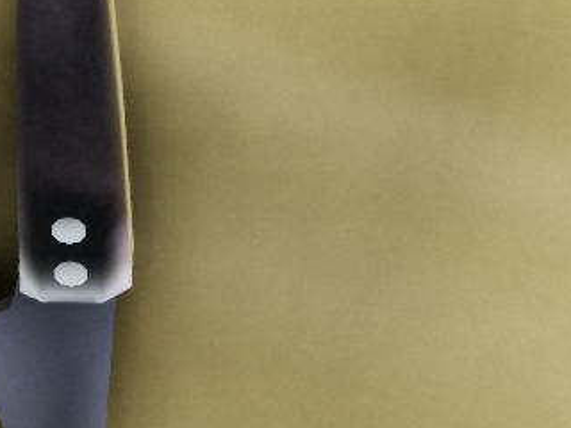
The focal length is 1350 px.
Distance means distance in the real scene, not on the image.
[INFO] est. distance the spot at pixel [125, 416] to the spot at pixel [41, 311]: 0.024 meters
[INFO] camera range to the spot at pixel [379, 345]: 0.125 meters
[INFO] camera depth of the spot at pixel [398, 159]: 0.110 meters
